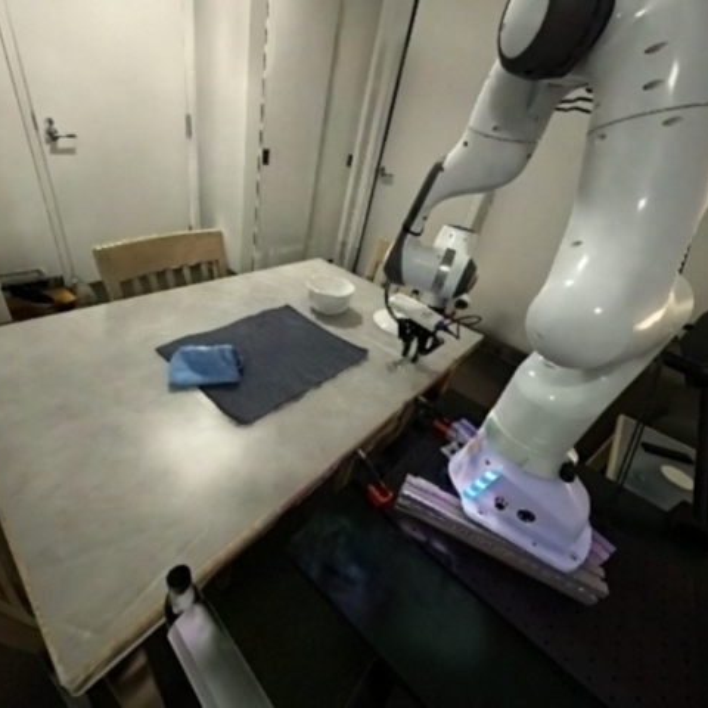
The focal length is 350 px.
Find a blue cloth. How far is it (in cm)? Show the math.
Position in the image: (185, 365)
Edge pixels: (168, 365), (241, 365)
Span in pixels = 241 - 168 = 73 px
Actual span ≈ 15.4 cm
Depth = focal length × actual span / span in pixels = 350 × 15.4 / 73 = 73.8 cm
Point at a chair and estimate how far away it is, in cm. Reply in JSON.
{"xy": [136, 261], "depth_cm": 102.1}
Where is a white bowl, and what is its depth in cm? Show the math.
Position in the image: (323, 295)
Edge pixels: (307, 295), (352, 295)
Span in pixels = 352 - 307 = 45 px
Actual span ≈ 13.7 cm
Depth = focal length × actual span / span in pixels = 350 × 13.7 / 45 = 106.6 cm
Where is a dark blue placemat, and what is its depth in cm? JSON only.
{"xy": [298, 360], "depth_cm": 86.4}
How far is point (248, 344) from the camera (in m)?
0.888
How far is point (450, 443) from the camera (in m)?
0.733
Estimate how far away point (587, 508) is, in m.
0.505
